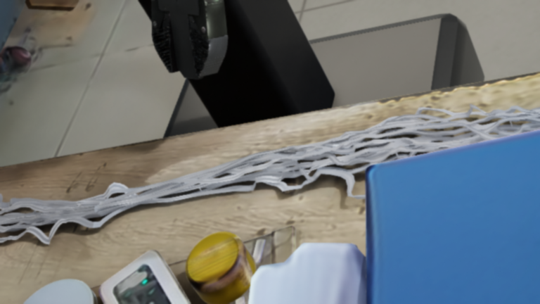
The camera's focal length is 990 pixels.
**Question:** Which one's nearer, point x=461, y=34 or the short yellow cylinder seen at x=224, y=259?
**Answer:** the short yellow cylinder seen at x=224, y=259

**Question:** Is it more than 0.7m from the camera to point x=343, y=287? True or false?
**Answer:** false

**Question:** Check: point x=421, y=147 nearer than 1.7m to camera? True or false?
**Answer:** true

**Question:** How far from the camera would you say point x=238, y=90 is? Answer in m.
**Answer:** approximately 1.57m

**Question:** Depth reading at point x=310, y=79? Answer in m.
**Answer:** approximately 1.65m

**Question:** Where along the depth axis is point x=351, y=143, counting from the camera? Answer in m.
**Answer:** approximately 0.86m

